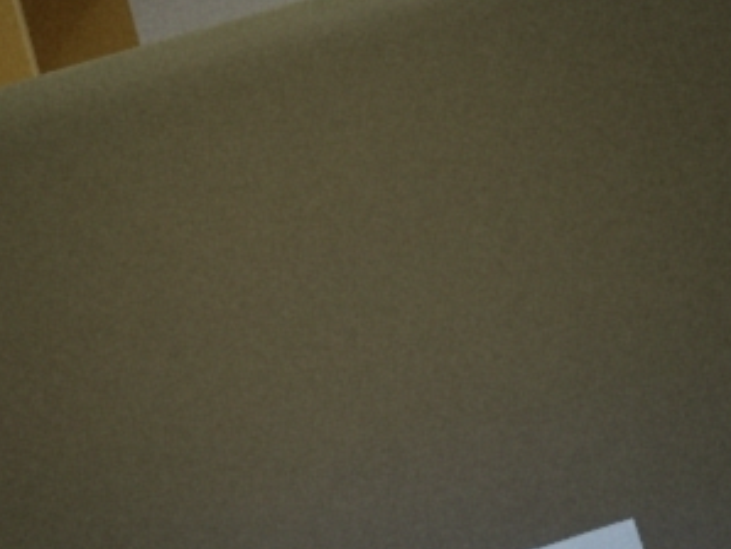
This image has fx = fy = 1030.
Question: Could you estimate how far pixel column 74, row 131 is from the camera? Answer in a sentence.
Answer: From the viewpoint of this photo, pixel column 74, row 131 is 9.1 cm away.

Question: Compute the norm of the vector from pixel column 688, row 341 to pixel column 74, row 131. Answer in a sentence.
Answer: Between pixel column 688, row 341 and pixel column 74, row 131, the distance is 5.8 cm.

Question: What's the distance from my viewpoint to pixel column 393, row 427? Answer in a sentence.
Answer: Seen from the camera, pixel column 393, row 427 lies at a depth of 9.2 cm.

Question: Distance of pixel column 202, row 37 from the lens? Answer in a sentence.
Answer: In camera coordinates, pixel column 202, row 37 has a depth of 9.2 cm.

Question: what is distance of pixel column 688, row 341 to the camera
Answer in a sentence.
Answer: Seen from the camera, pixel column 688, row 341 lies at a depth of 9.3 cm.

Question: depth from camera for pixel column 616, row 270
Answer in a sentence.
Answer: Seen from the camera, pixel column 616, row 270 lies at a depth of 9.2 cm.

